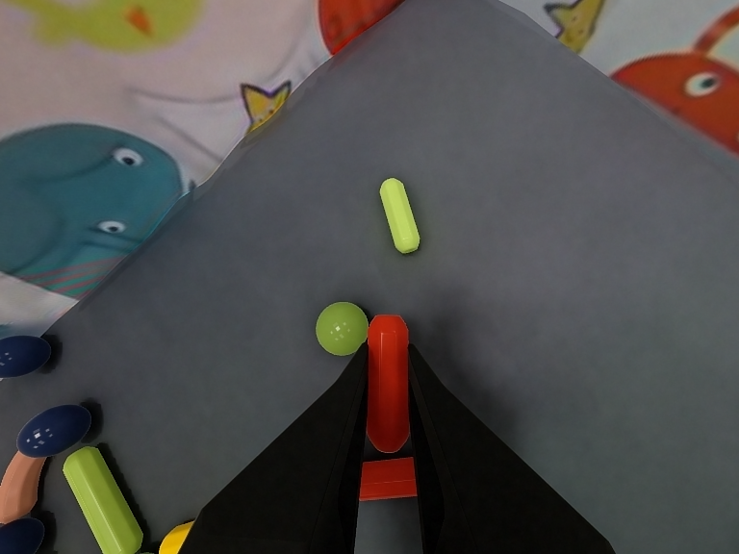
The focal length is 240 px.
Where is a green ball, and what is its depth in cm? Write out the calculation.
Pixel: (341, 322)
Opposite edges: (323, 347), (360, 309)
Apparent size = √((360 - 323)² + (347 - 309)²) = 53 px
Physical size ≈ 3.3 cm
Distance = focal length · physical size / apparent size = 240 · 3.3 / 53 = 14.9 cm
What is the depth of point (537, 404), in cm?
15.0
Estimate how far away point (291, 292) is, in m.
0.188
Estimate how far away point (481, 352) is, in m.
0.160
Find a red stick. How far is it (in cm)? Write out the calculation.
Pixel: (393, 337)
Opposite edges: (387, 315), (387, 453)
Apparent size = 453 - 315 = 138 px
Physical size ≈ 5.4 cm
Distance = focal length · physical size / apparent size = 240 · 5.4 / 138 = 9.4 cm
